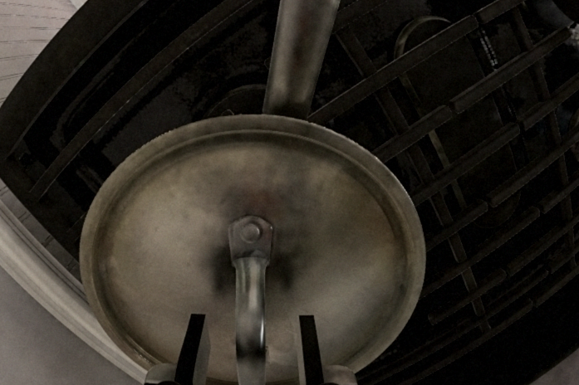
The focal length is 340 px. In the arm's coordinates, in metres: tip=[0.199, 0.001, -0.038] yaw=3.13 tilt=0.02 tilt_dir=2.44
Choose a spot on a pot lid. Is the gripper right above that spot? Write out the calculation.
Pot lid: at (262, 206)
Spot straight below the gripper: (253, 301)
Gap right in the image: about 0.004 m
Gap up in the image: about 0.048 m
Image right, in the arm's axes = (cos(yaw), sin(yaw)) = (cos(3.13), sin(3.13)) = (-1.000, 0.012)
Image up, in the arm's axes = (-sin(yaw), cos(yaw)) = (-0.012, -1.000)
Move = gap right * image right + gap up * image up = 0.004 * (-1.000, 0.012) + 0.048 * (-0.012, -1.000) = (-0.005, -0.048) m
New position = tip + move = (0.199, 0.001) + (-0.005, -0.048) = (0.194, -0.047) m
Length of the move = sqrt((-0.005)^2 + (-0.048)^2) = 0.048 m
Lined up (within 0.02 m)? 0.048 >= 0.02, so no
